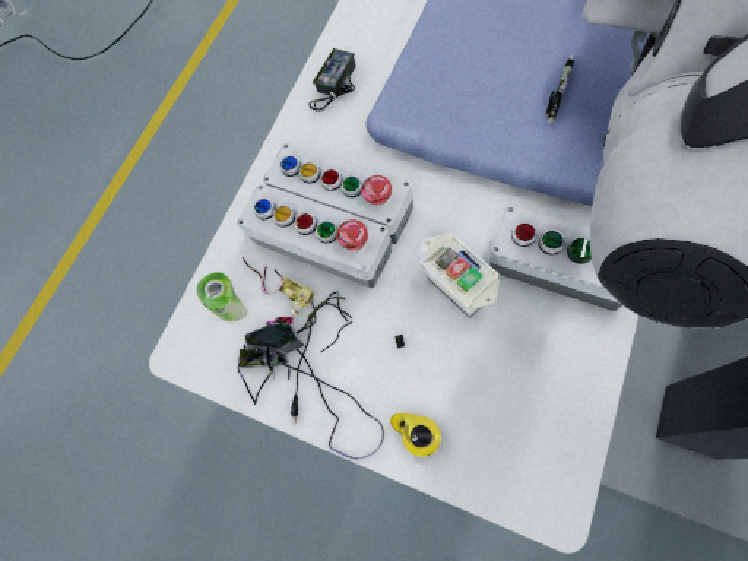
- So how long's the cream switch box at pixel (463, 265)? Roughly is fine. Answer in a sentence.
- The maximum extent of the cream switch box at pixel (463, 265) is roughly 12 cm.
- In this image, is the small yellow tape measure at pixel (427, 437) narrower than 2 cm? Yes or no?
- No
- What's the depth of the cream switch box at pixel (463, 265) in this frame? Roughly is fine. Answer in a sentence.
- The cream switch box at pixel (463, 265) lies at roughly 57 cm from the camera.
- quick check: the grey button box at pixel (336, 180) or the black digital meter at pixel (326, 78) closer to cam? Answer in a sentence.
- Between the grey button box at pixel (336, 180) and the black digital meter at pixel (326, 78), the one closer to the camera is the grey button box.
